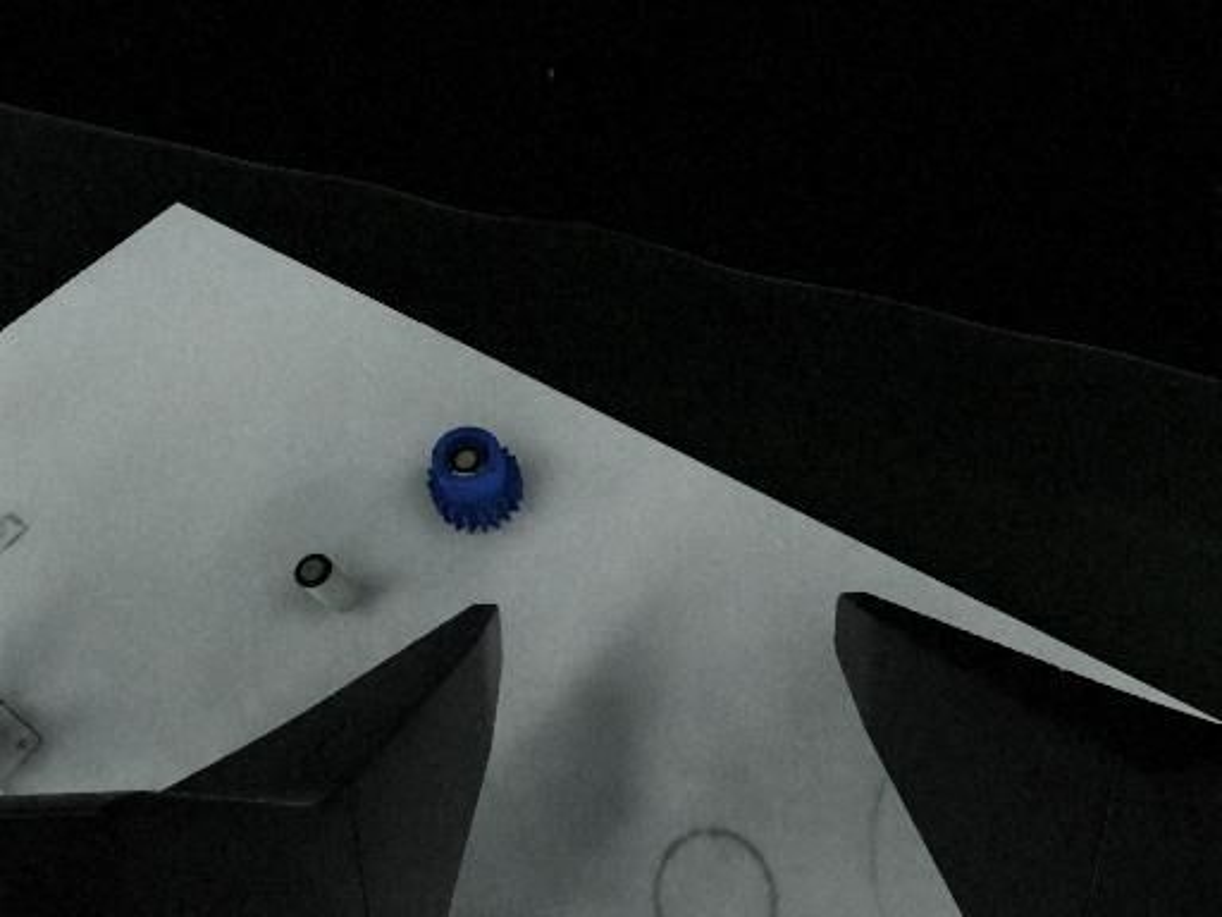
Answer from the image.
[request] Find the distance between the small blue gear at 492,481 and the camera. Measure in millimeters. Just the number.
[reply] 152
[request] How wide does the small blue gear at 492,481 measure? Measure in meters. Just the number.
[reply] 0.02
